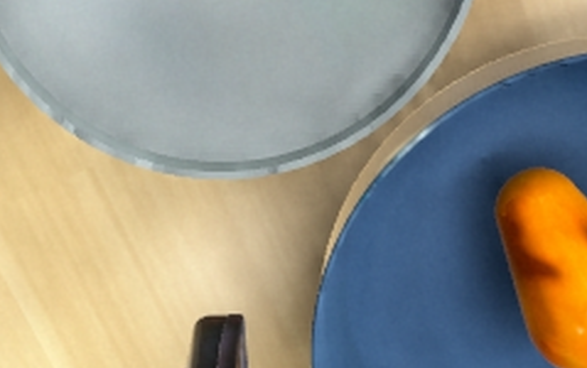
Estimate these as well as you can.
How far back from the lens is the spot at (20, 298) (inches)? 11.5 inches
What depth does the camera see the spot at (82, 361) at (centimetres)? 29.8 centimetres
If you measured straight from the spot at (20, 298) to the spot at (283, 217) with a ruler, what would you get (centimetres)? 6.5 centimetres
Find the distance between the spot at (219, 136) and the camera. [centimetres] 18.6 centimetres
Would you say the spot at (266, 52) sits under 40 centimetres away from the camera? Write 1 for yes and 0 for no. 1
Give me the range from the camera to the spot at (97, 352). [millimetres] 297 millimetres
